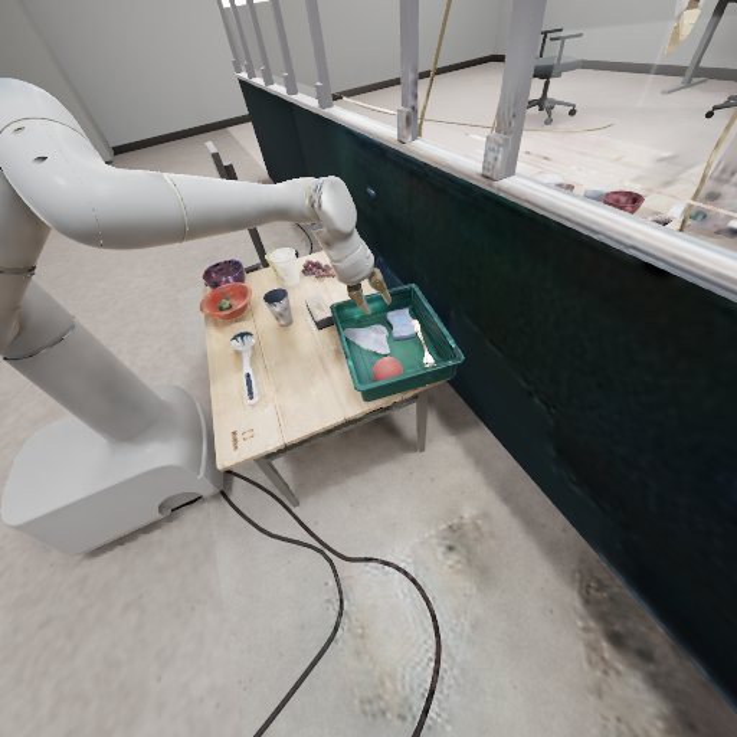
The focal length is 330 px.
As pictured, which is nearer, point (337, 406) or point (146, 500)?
point (337, 406)

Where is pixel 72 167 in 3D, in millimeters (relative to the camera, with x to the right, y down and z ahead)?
(-323, -219, 361)

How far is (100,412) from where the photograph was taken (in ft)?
2.770

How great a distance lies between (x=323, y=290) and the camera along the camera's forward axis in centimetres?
114.0

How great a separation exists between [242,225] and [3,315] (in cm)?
40.9

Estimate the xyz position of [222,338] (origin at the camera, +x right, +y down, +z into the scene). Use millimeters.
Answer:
(-455, -92, 1030)

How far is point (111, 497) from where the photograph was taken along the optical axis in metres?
0.927

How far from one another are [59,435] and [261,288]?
30.88 inches

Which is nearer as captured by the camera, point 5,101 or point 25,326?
point 5,101

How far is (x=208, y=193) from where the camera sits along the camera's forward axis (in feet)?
1.493

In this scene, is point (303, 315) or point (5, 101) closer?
point (5, 101)

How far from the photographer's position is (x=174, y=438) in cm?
100.0

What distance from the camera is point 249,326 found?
1.056 meters

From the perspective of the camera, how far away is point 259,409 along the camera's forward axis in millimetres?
830

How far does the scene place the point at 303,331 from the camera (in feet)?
3.305

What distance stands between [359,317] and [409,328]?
0.543 feet

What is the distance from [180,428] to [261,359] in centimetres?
36.1
